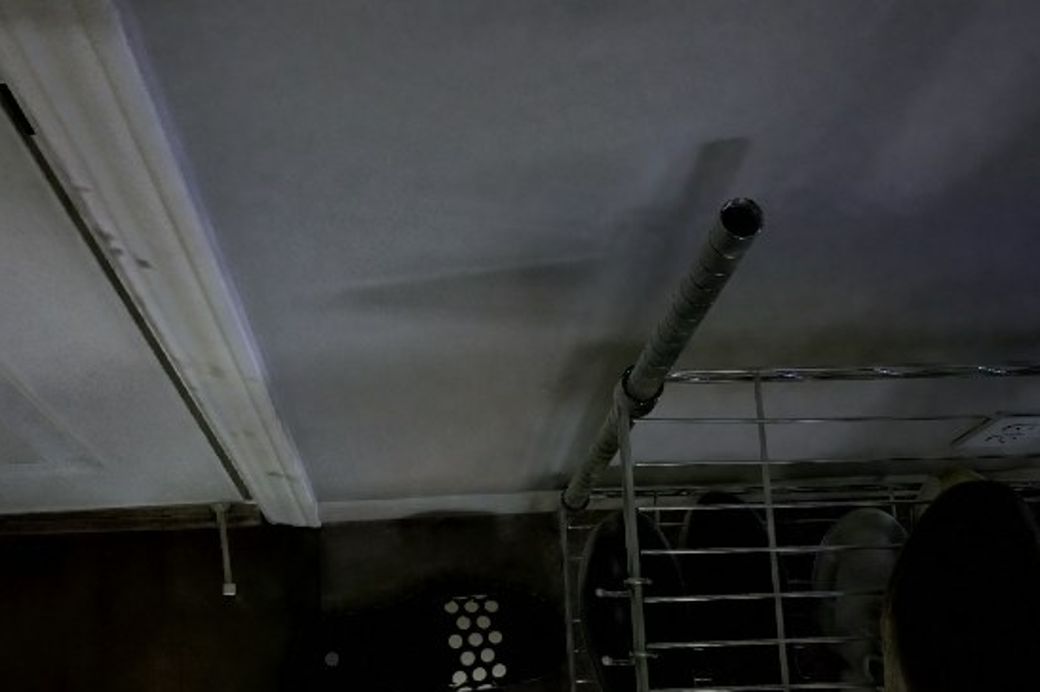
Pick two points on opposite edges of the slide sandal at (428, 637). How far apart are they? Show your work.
Real size ≈ 10.7 cm
Edge pixels: (423, 587), (434, 688)
Size in pixels = √((434 - 423)² + (688 - 587)²) = 102 px
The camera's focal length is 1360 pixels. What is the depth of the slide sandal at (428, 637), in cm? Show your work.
Distance = focal length × real size / size in pixels = 1360 × 10.7 / 102 = 142.7 cm
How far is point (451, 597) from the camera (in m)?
1.470
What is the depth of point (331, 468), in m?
1.305
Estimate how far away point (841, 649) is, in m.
1.277
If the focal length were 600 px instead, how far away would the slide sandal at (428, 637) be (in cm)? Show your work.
Distance = focal length × real size / size in pixels = 600 × 10.7 / 102 = 62.9 cm
